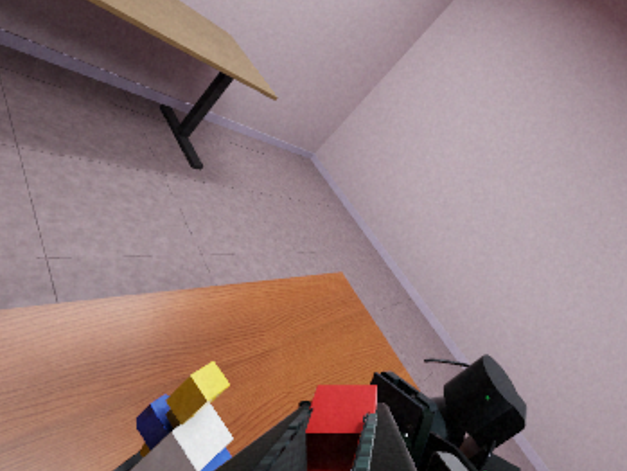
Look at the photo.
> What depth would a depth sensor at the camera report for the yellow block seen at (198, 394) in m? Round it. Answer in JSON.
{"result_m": 0.20}
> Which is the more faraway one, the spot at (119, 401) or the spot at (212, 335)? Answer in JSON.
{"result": "spot at (212, 335)"}
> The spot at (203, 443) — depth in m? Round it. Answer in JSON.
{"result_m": 0.21}
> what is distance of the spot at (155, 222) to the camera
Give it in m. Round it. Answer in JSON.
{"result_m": 1.94}
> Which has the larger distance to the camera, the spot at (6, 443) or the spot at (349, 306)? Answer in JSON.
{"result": "spot at (349, 306)"}
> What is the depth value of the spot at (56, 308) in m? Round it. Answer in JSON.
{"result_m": 0.61}
